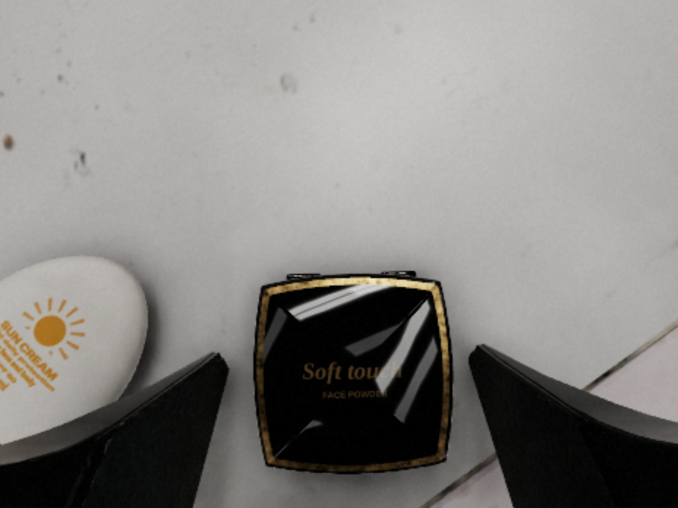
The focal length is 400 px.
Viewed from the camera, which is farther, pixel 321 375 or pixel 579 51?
pixel 579 51

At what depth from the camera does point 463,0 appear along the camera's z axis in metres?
0.161

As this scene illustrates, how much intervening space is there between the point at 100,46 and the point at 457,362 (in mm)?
188

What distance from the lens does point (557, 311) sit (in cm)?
14.9

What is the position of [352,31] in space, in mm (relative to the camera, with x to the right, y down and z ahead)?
(6, -87, 163)

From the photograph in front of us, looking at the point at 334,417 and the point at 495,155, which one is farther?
the point at 495,155

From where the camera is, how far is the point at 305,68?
16.3cm

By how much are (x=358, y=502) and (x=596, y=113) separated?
177 mm

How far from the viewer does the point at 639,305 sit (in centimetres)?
14.7

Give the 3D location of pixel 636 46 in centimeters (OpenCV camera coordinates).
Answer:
(11.6, -8.0, 15.5)

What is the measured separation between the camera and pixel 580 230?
0.494ft

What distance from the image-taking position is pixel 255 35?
165mm

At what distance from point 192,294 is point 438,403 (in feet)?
0.333

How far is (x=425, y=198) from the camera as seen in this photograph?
156mm

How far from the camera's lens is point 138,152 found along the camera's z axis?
165 mm

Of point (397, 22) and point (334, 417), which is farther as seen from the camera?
point (397, 22)
